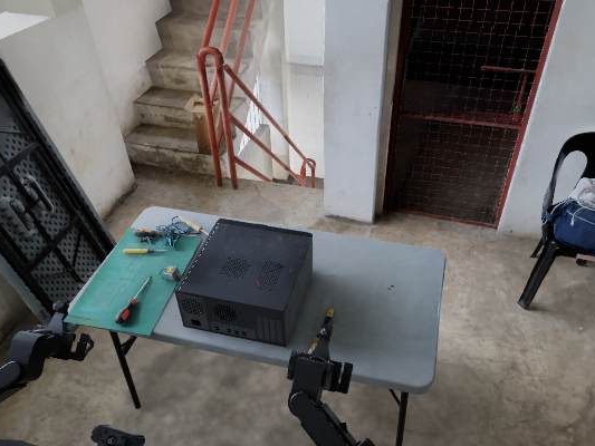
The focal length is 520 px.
1. What is the distance between the camera and the white cloth at <589, 192> (metres)?
2.36m
2. Camera distance of the green mat at <89, 310> (metres)?
1.75m
3. Is pixel <452, 261> nearer the camera than the black computer case at <255, 292> is? Reply YES or NO.
NO
4. Measure the straight-line distance from the green mat at <89, 310> to the black computer case at <255, 292>. (in metres)
0.60m
5. Roughly how far is pixel <365, 152> from the white cloth at <589, 192> in the actual scene (metres)?
1.12m
6. I'm trying to figure out if pixel <365, 152> or pixel <577, 16> is closer to the camera. Which?
pixel <577, 16>
